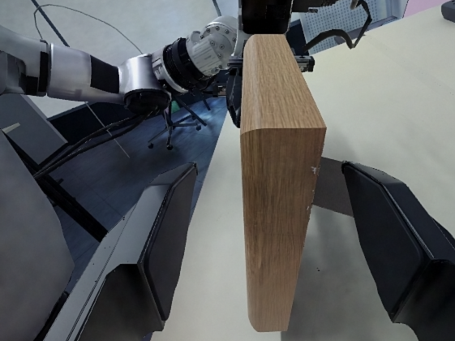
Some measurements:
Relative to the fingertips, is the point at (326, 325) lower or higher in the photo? Lower
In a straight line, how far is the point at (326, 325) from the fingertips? About 0.171 meters
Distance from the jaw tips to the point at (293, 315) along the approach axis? About 0.024 meters
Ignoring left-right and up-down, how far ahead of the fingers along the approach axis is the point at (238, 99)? About 0.097 meters
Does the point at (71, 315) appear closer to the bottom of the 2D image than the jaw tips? Yes
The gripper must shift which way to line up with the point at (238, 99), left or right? Left
